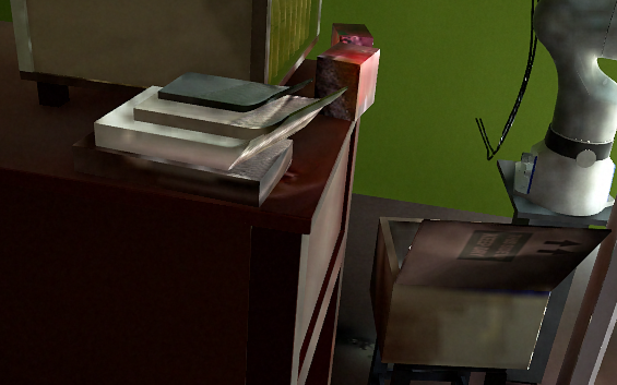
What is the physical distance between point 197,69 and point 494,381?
74.7cm

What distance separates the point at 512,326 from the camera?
1.079 metres

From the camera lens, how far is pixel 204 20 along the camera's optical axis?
69.4cm

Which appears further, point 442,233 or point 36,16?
point 442,233

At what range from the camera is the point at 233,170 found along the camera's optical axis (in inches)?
24.07

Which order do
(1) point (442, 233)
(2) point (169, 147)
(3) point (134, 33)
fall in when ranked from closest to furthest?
(2) point (169, 147) → (3) point (134, 33) → (1) point (442, 233)

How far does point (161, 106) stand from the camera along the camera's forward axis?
641 millimetres

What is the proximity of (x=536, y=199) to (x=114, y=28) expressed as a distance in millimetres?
876

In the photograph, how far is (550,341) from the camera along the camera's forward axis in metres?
1.468

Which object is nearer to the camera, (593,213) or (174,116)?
(174,116)

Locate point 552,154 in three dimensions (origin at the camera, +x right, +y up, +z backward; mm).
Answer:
(445, 70, -1265)

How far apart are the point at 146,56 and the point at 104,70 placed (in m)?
0.055

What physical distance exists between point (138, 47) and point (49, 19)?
0.101 meters

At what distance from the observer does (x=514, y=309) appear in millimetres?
1064

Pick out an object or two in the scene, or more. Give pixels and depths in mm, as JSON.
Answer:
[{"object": "dark brown book", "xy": [273, 165], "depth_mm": 630}, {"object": "open brown box", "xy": [454, 301], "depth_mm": 1055}]

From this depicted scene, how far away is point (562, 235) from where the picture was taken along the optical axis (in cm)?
88.2

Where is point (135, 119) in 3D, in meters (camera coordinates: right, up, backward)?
(-0.161, 0.068, -0.637)

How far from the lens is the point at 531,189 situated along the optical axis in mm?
1304
